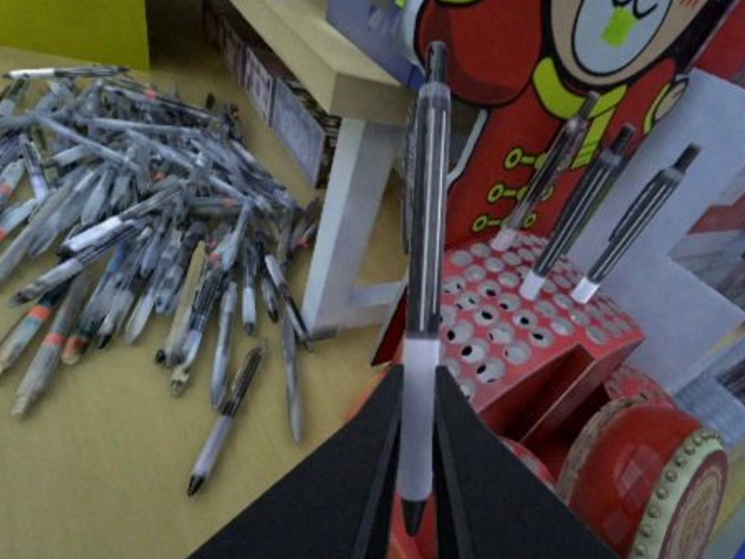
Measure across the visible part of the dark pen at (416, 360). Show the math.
Real size ≈ 14.2 cm
Edge pixels: (408, 535), (431, 43)
Apparent size = √((431 − 408)² + (535 − 43)²) = 493 px
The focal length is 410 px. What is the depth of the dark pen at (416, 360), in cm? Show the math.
Depth = focal length × real size ÷ apparent size = 410 × 14.2 ÷ 493 = 11.8 cm
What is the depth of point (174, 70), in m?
0.72
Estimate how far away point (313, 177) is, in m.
0.59
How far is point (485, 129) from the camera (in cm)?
21.3
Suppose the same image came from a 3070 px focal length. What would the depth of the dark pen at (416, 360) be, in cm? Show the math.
Depth = focal length × real size ÷ apparent size = 3070 × 14.2 ÷ 493 = 88.4 cm
